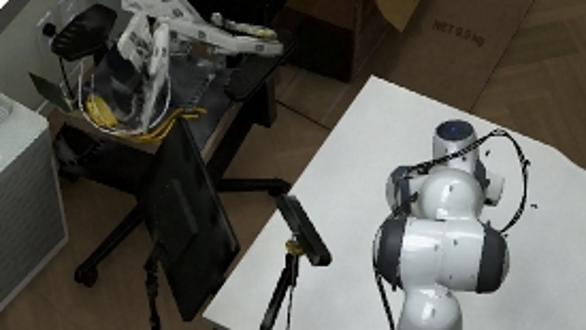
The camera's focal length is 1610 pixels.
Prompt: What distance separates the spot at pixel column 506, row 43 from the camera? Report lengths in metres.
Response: 4.97 m

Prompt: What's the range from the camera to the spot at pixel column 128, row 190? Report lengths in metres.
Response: 4.10 m

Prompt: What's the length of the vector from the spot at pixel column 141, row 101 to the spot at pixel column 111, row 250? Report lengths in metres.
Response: 0.47 m

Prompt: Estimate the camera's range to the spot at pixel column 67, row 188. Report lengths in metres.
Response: 4.63 m

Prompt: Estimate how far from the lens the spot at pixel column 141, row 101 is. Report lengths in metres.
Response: 4.14 m

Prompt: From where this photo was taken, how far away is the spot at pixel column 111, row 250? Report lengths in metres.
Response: 4.37 m

